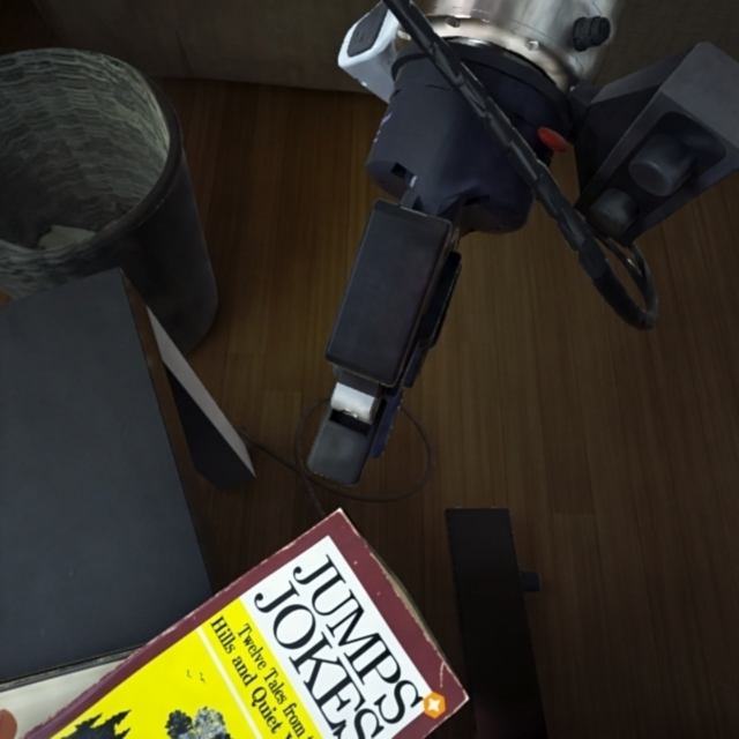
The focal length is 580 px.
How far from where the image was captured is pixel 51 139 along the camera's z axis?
71.3 centimetres

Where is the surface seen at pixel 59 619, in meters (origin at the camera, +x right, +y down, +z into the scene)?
(-0.162, 0.130, 0.304)

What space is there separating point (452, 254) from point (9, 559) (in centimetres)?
28.3

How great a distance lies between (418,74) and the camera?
0.23 m

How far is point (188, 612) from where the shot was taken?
1.004 ft

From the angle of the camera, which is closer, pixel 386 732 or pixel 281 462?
pixel 386 732

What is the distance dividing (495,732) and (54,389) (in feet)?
1.82

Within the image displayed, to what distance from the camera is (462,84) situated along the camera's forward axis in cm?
19.5

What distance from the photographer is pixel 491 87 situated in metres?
0.22

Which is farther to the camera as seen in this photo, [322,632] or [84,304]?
[84,304]

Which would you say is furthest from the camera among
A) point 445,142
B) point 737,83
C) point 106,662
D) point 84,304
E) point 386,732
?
point 84,304

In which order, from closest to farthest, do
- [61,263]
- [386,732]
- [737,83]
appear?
[737,83]
[386,732]
[61,263]

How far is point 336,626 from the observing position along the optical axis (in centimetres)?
27.4

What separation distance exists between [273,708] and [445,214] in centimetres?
22.6

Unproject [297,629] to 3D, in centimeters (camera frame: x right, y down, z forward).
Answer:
(-3.4, 12.2, 27.3)

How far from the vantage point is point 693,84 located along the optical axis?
0.19 metres

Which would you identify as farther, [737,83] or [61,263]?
[61,263]

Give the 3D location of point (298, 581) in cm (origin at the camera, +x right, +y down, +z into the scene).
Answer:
(-3.4, 10.2, 28.1)

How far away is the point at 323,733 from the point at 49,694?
13.4 cm

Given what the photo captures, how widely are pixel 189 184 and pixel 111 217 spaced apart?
10.10 inches

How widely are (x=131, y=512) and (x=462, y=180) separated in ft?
0.82

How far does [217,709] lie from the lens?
26.1cm

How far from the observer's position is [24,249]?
75.2 centimetres
